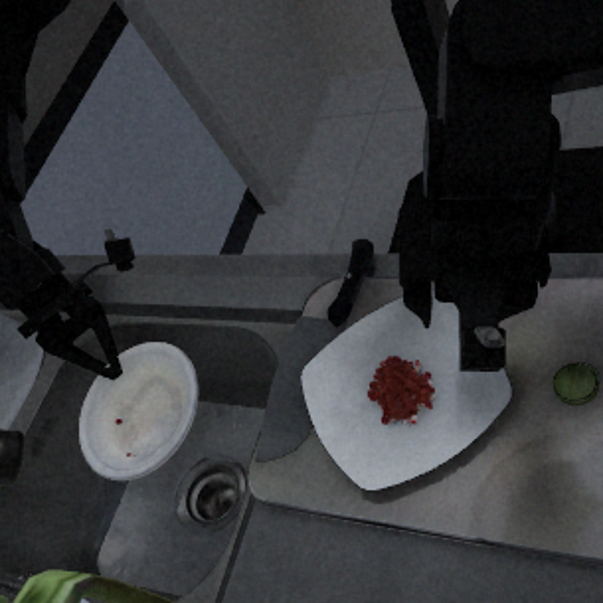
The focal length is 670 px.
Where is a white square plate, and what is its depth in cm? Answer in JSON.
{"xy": [374, 337], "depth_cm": 69.3}
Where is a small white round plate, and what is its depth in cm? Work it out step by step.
Pixel: (171, 398)
Edges: (87, 463), (189, 361)
Size in pixels = √((189 − 87)² + (463 − 361)²) = 144 px
True size ≈ 15.0 cm
Distance = focal length × true size / size in pixels = 670 × 15.0 / 144 = 69.8 cm
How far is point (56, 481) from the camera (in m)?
0.91
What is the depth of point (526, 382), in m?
0.62
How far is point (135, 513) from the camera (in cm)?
96.0
